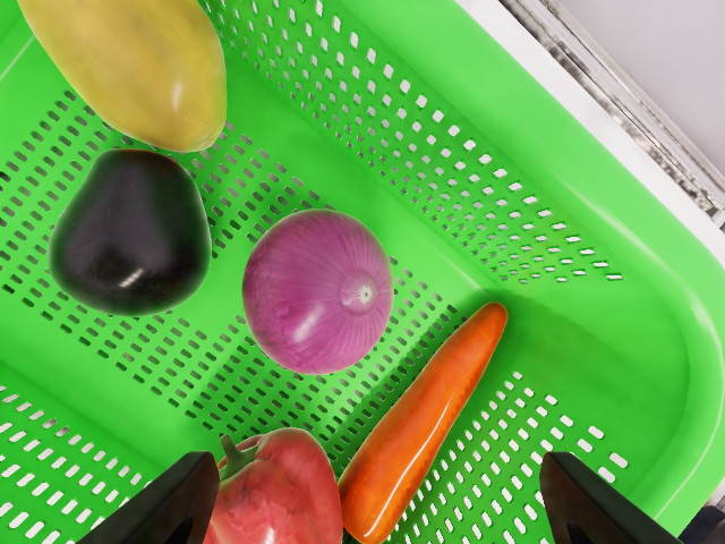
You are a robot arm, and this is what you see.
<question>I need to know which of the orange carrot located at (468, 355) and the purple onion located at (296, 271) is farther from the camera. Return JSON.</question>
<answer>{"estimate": "orange carrot"}</answer>
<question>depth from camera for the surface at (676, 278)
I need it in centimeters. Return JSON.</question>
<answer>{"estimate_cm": 10.4}</answer>
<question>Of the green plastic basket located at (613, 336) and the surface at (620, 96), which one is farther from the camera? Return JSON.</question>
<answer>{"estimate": "surface at (620, 96)"}</answer>
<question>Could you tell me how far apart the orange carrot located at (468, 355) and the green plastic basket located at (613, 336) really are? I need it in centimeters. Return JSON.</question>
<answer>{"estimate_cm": 6.3}</answer>
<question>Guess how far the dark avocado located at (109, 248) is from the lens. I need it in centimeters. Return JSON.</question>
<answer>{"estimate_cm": 12.5}</answer>
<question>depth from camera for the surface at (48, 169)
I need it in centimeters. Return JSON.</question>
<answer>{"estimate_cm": 17.3}</answer>
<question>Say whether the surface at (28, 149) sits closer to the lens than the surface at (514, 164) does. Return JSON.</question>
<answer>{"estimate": false}</answer>
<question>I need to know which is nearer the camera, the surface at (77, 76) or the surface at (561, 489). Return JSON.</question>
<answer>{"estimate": "surface at (561, 489)"}</answer>
